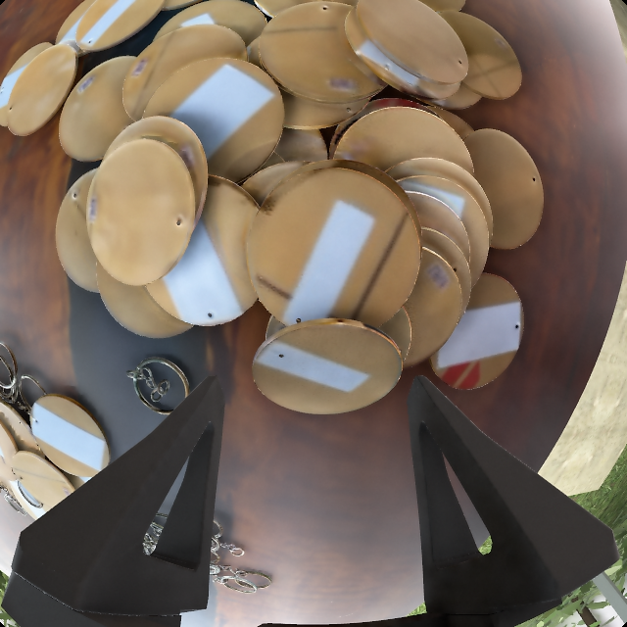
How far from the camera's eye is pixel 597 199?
4.21 inches

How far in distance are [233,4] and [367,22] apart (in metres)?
0.06

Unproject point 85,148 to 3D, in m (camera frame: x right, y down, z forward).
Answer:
(-0.094, -0.068, 0.087)

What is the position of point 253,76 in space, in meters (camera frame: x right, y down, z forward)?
(-0.020, -0.079, 0.078)

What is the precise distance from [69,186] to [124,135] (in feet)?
0.14

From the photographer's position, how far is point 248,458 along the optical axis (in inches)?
4.84

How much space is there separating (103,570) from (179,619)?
0.04 m

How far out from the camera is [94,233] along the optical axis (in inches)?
3.46

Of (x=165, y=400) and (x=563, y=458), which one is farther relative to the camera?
(x=563, y=458)

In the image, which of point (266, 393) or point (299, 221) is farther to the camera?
point (266, 393)

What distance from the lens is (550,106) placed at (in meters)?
0.10

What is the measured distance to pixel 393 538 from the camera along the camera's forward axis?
0.14 meters

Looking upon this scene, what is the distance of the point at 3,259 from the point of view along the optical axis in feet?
0.31

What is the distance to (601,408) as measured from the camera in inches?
43.46

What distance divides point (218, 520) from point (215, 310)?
120 mm

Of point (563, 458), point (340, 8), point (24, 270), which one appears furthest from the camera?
point (563, 458)

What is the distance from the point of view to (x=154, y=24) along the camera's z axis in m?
0.08
